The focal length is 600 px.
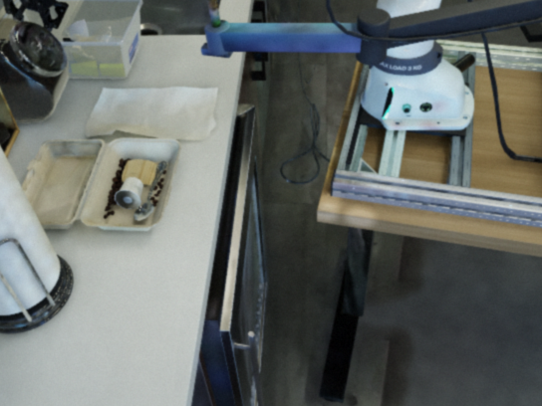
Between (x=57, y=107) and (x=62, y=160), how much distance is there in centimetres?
19.6

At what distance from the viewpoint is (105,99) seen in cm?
137.1

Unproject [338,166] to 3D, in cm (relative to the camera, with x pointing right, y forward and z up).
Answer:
(12.6, 112.2, 6.8)

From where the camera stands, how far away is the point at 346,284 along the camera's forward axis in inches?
66.81

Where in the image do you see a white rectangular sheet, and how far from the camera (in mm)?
(129, 108), 1351 mm

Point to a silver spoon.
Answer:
(144,213)

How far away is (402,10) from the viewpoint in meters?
1.05

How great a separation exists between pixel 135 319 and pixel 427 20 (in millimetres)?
651

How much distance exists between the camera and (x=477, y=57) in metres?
1.36

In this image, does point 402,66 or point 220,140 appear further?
point 220,140

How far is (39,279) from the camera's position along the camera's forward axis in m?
0.92

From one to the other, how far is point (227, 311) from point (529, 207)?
0.55m

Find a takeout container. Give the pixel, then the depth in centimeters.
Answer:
(51,183), 119.5 centimeters

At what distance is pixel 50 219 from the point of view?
1131 millimetres

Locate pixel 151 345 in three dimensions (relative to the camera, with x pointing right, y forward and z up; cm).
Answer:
(-18.9, 94.7, -22.7)

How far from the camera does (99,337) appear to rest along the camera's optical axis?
0.96m

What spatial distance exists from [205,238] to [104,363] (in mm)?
283

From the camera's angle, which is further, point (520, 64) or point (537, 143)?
point (520, 64)

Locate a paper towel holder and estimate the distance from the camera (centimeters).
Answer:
[59,286], 100.0 centimeters

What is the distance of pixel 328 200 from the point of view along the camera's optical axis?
1114 millimetres

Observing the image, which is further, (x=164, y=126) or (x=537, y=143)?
(x=164, y=126)
